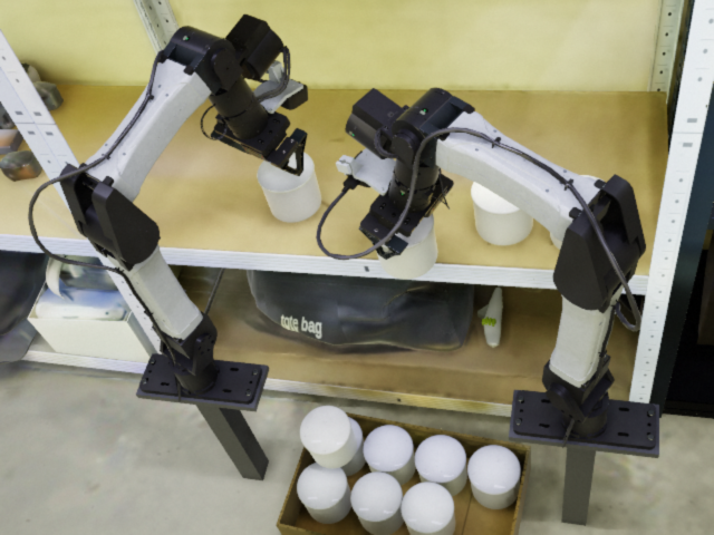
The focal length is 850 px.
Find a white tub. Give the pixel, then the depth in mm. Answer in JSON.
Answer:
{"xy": [344, 459], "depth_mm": 1522}

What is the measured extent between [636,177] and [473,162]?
1.621 feet

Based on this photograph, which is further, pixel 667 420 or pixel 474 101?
pixel 667 420

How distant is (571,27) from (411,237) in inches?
19.85

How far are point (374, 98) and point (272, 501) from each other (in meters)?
0.89

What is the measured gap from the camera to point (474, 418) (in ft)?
5.43

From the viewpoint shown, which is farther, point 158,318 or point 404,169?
point 158,318

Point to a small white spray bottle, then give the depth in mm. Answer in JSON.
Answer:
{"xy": [491, 330], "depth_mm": 1657}

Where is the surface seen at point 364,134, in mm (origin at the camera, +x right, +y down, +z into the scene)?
(9, -166, 1051)

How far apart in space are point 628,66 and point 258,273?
0.74 metres

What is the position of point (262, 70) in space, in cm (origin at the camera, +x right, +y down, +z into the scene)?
(-13.0, -27.1, 116.4)

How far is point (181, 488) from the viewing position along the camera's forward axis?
1668mm

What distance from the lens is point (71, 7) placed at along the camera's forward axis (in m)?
1.57

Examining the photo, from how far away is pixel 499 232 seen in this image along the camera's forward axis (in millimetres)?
1256

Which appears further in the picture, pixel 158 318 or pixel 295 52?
pixel 295 52

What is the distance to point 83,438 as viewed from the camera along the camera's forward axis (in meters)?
1.78

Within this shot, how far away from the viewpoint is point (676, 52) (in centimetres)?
139.0

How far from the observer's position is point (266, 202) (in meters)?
1.42

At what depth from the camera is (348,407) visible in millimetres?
1717
